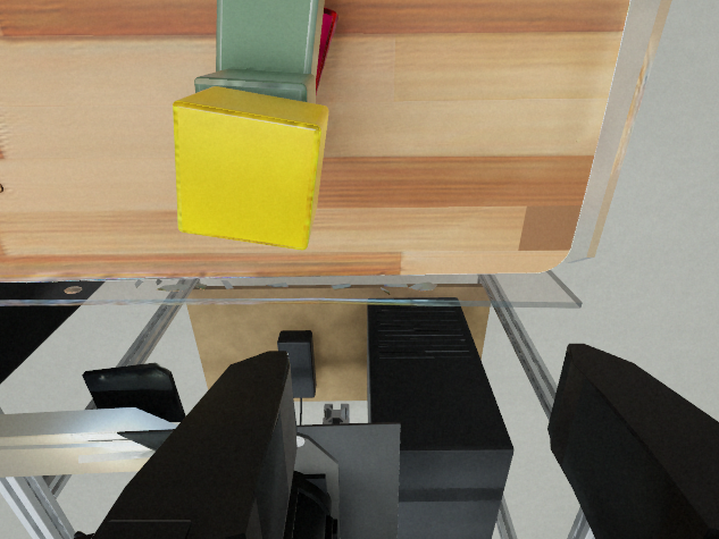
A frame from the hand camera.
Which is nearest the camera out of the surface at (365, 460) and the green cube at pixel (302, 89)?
The green cube at pixel (302, 89).
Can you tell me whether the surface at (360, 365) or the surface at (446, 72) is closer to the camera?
The surface at (446, 72).
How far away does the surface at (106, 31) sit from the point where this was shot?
Around 7.7 inches.
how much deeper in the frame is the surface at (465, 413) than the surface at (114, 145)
Around 11.0 inches.
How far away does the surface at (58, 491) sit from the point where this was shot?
Around 15.8 inches.
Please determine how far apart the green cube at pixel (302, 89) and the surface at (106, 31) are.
Around 6.4 inches.
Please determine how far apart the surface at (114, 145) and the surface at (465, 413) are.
Around 17.9 inches.
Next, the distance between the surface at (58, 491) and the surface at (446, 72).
Around 19.6 inches.
